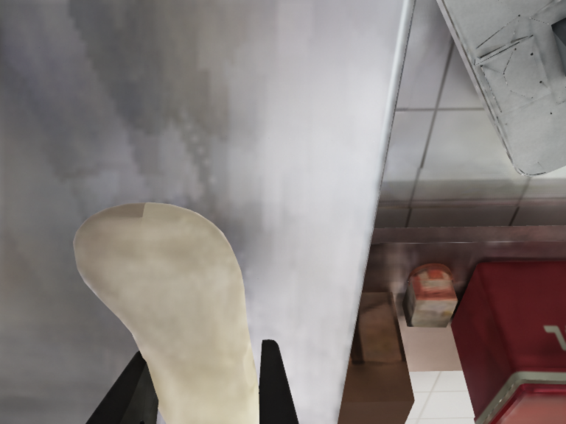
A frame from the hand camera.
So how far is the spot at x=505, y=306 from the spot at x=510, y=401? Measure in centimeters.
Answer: 22.1
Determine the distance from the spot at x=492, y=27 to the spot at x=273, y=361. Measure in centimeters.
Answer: 79.6
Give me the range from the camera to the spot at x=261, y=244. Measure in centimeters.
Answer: 20.8
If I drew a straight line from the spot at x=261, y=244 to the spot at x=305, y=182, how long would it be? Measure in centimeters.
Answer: 3.8
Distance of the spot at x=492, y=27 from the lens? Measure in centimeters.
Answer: 76.9
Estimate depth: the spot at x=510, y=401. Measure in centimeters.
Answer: 116.6
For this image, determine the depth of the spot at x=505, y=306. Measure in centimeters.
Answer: 125.2
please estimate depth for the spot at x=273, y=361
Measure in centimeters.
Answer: 10.9
